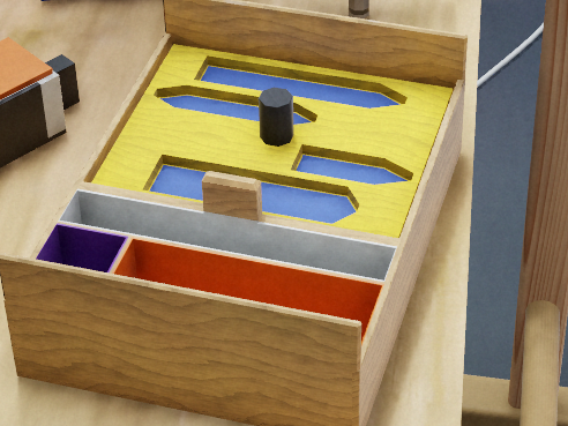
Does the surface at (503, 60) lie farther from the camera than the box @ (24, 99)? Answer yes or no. Yes.
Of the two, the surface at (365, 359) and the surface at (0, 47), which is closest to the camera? surface at (365, 359)
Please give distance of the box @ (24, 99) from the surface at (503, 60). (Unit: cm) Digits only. 124.4
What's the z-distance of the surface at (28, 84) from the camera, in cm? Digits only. 73.1
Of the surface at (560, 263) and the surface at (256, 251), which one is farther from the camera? surface at (560, 263)
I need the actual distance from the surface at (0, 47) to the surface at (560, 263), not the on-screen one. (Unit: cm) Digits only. 70.3
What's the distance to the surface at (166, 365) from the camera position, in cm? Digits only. 61.6
